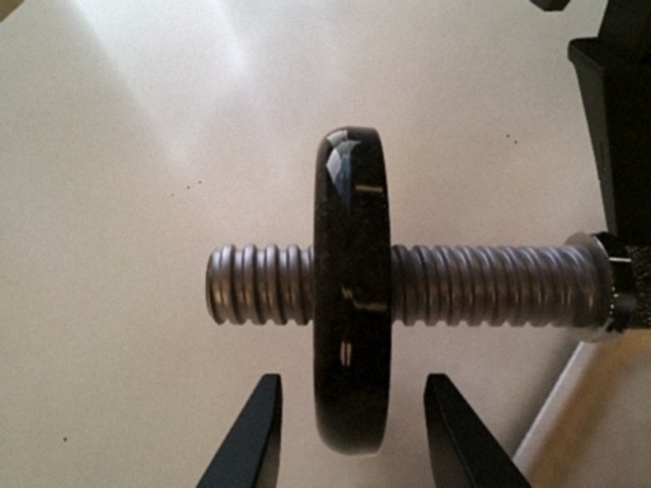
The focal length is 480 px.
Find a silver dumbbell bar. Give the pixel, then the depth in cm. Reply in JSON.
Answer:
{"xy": [576, 281], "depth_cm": 13.2}

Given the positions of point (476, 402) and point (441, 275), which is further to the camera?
point (476, 402)

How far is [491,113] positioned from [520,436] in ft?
0.54

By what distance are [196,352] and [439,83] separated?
0.652ft

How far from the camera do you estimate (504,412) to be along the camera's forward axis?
0.18 m

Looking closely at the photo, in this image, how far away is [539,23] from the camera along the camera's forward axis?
11.33 inches

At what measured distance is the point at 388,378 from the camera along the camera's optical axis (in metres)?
0.10

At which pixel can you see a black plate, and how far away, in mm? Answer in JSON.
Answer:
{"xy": [359, 371], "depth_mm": 99}

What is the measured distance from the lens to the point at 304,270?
13.4 cm

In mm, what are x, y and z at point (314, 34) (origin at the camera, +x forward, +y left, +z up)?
(322, 7, 141)

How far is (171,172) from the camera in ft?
0.91

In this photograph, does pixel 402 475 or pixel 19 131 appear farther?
pixel 19 131

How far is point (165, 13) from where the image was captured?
0.37 meters

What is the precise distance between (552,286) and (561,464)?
0.07m

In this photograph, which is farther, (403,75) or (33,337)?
(403,75)

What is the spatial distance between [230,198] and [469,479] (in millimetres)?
202

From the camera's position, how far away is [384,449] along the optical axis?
0.592 feet

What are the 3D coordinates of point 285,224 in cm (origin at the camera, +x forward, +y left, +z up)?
(24.4, 2.0, 1.0)

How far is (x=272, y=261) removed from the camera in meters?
0.13
